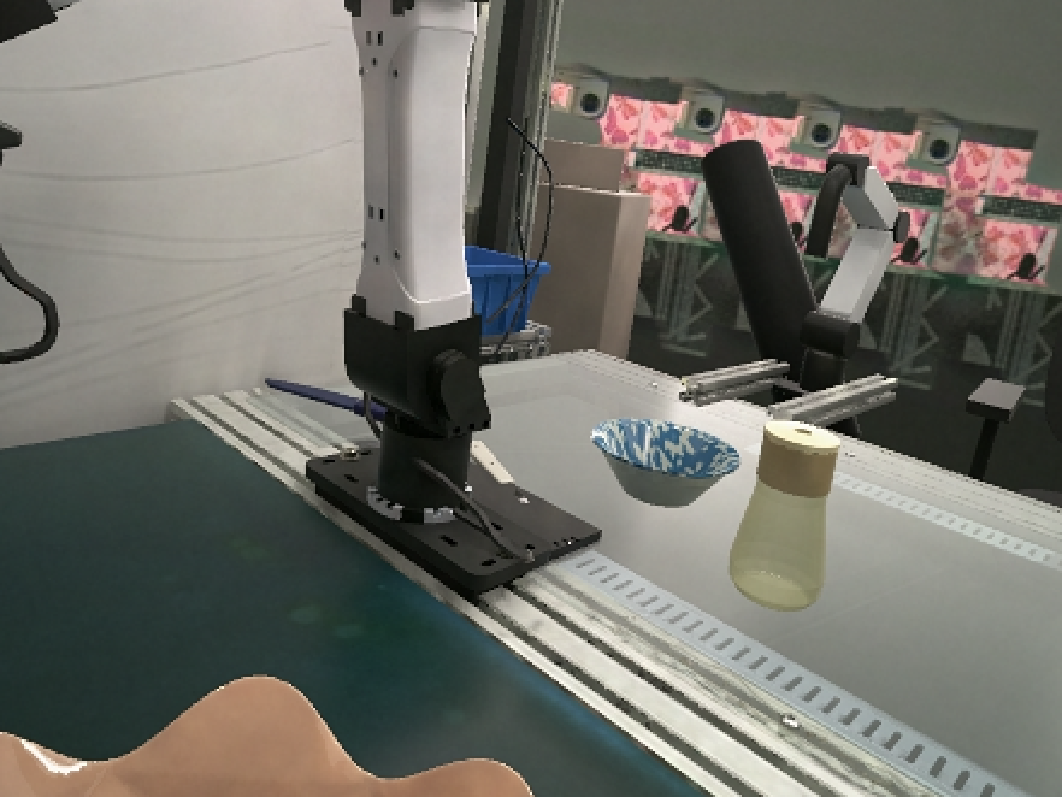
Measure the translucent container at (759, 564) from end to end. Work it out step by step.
True size ≈ 7.4 cm
Opposite edges: (766, 606), (796, 496)
Size in the image = √((796 - 766)² + (606 - 496)²) = 114 px
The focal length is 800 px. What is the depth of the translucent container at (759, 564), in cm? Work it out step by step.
Distance = focal length × true size / size in the image = 800 × 7.4 / 114 = 51.9 cm
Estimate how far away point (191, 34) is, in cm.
69.5
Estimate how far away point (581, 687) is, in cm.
42.1
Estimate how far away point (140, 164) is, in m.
0.688
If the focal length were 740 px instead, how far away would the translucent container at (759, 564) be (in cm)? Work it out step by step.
Distance = focal length × true size / size in the image = 740 × 7.4 / 114 = 48.0 cm
